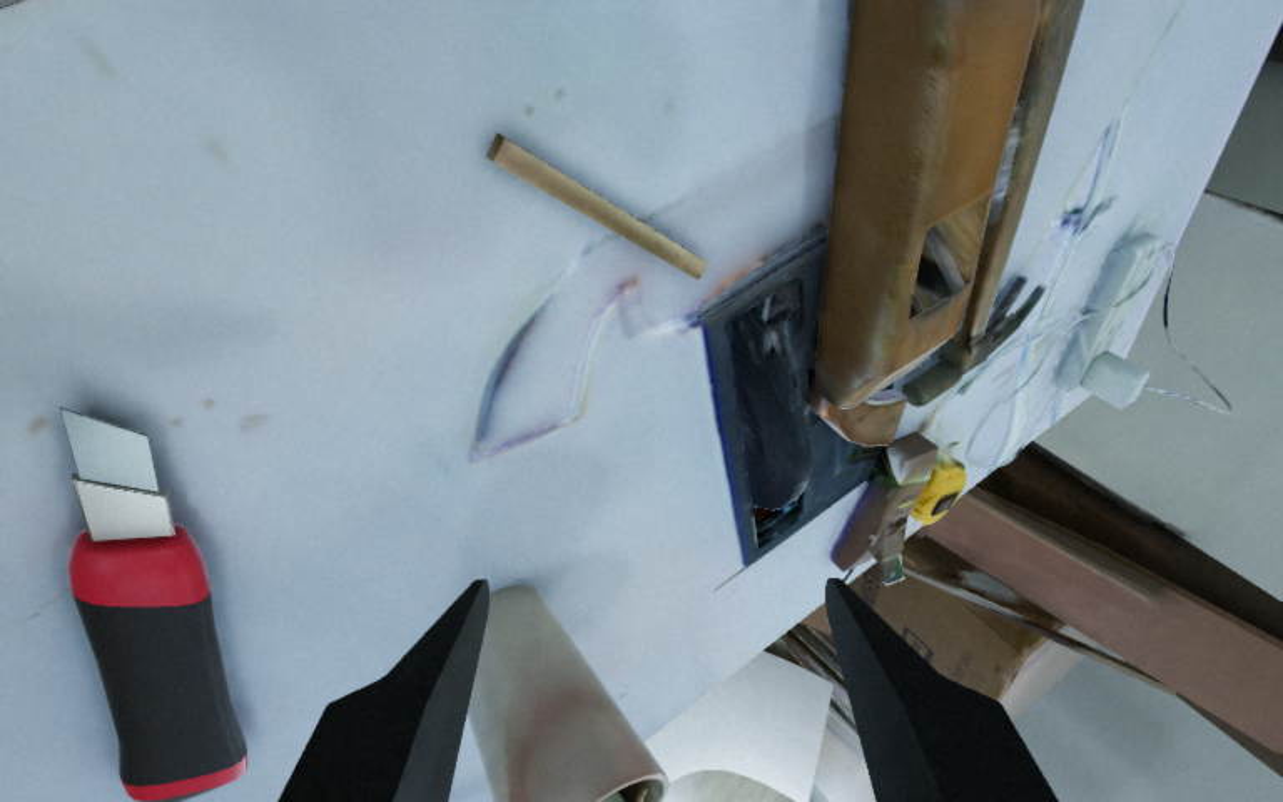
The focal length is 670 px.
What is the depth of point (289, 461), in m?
0.243
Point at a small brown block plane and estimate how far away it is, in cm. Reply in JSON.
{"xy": [906, 463], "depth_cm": 49.8}
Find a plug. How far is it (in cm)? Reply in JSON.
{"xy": [1103, 370], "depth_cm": 59.7}
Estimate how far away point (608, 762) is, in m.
0.282
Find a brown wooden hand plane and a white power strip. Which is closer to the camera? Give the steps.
Brown wooden hand plane: at (941, 117), depth ~ 25.2 cm
White power strip: at (1143, 256), depth ~ 53.6 cm
Compare the depths: 25.2 < 53.6
Closer to the camera: brown wooden hand plane
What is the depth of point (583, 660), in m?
0.333
